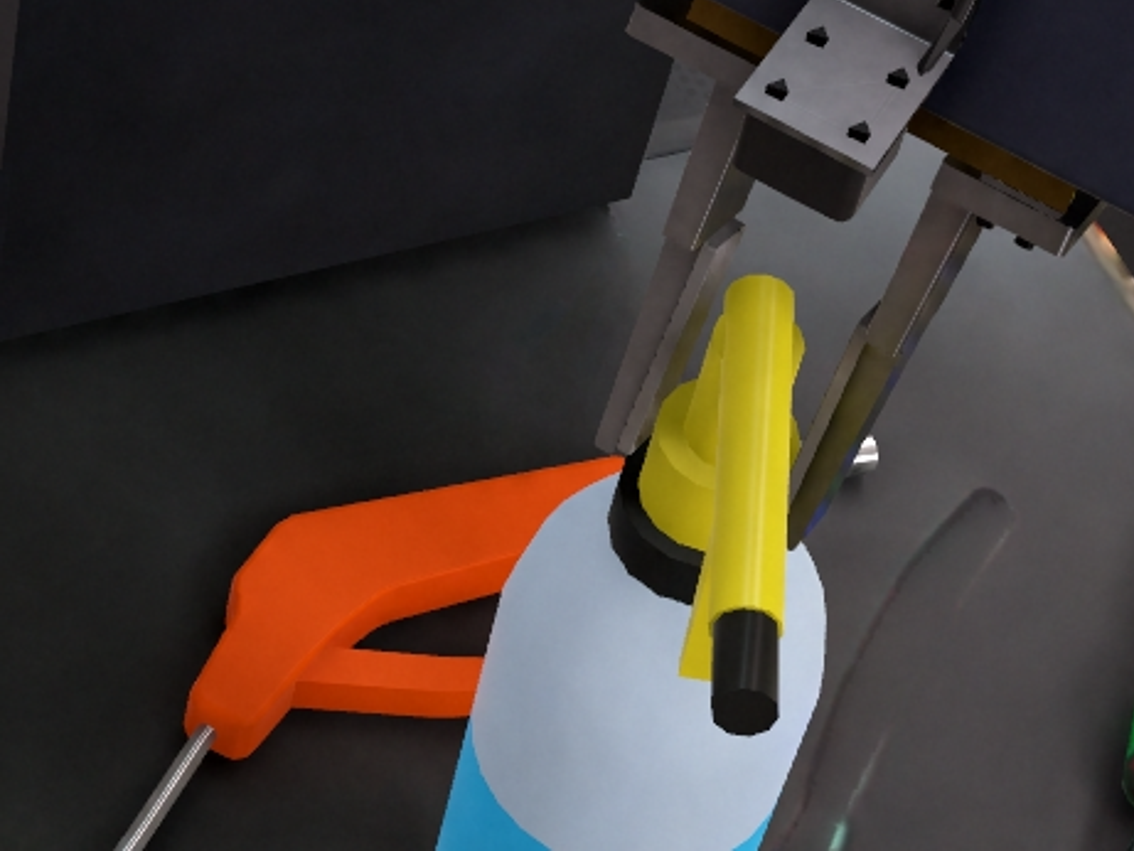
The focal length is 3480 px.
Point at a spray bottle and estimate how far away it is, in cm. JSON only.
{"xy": [584, 704], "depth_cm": 70.9}
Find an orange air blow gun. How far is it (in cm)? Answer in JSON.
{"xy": [274, 633], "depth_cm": 92.0}
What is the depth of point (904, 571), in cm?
101.0
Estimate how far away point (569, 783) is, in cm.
72.5
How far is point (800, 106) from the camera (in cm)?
59.6
